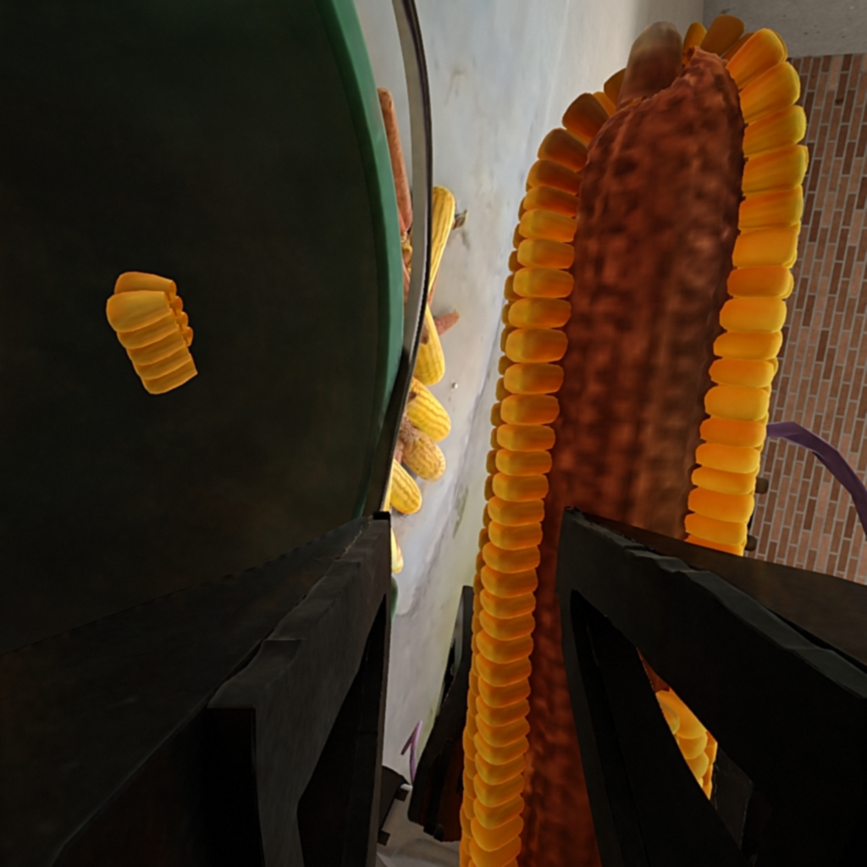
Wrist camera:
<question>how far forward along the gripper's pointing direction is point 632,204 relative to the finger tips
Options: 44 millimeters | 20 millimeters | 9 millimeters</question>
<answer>20 millimeters</answer>
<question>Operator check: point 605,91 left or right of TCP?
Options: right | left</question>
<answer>right</answer>
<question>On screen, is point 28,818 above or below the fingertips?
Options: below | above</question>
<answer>below</answer>
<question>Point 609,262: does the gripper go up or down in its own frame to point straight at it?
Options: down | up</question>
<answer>up</answer>
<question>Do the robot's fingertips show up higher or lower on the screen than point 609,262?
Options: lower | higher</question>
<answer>lower</answer>
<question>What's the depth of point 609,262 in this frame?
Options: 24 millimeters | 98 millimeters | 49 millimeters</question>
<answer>98 millimeters</answer>
